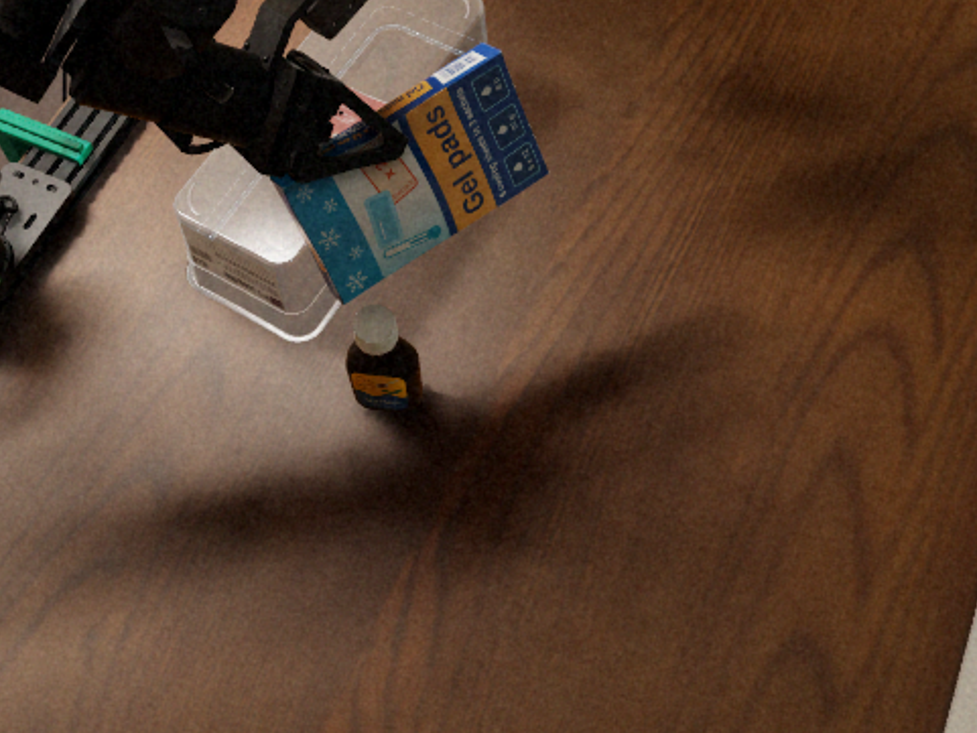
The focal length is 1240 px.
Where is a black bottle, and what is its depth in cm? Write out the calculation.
Pixel: (401, 372)
Edge pixels: (349, 380), (419, 371)
Apparent size = sqrt((419 - 349)**2 + (380 - 371)**2) = 71 px
Real size ~ 5.2 cm
Depth = focal length * real size / apparent size = 1240 * 5.2 / 71 = 90.8 cm
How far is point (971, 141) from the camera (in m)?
1.00
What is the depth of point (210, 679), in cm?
84.0
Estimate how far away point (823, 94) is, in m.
1.04
